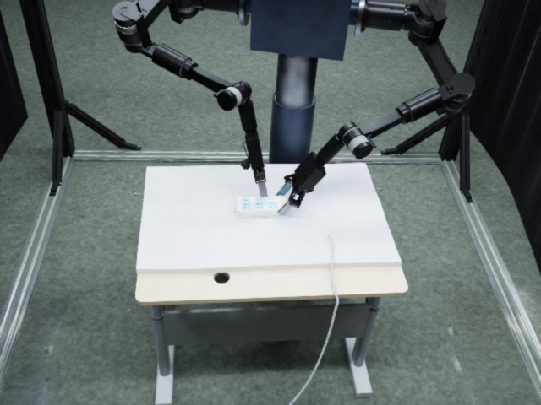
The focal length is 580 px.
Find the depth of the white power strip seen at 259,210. Estimated at 1.87 metres.
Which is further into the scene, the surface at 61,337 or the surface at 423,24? My answer is the surface at 61,337.
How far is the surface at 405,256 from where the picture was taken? Depth: 2.68 metres.
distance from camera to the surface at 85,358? That's 2.19 metres.
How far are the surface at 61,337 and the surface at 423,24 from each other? 1.75 metres
